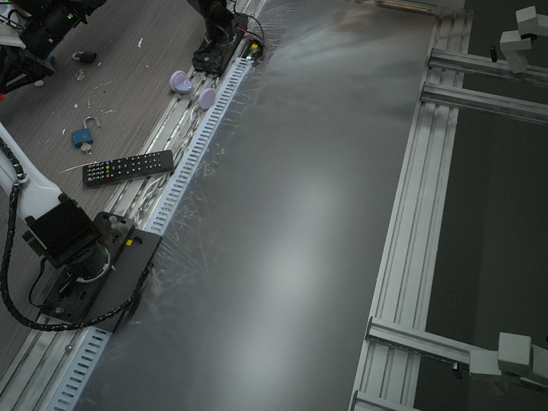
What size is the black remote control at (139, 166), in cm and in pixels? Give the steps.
Physical size: about 17.4 cm
Endpoints: (82, 177), (173, 160)
Apparent size = sqrt((173 - 82)^2 + (177 - 160)^2) = 93 px
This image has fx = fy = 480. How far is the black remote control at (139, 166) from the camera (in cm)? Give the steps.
Distance = focal length * physical size / apparent size = 480 * 17.4 / 93 = 89.8 cm
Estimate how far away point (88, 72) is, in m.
1.103
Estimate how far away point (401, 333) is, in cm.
72.6
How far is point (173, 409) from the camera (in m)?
0.692
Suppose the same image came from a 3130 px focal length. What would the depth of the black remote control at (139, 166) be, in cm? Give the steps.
Distance = focal length * physical size / apparent size = 3130 * 17.4 / 93 = 585.6 cm
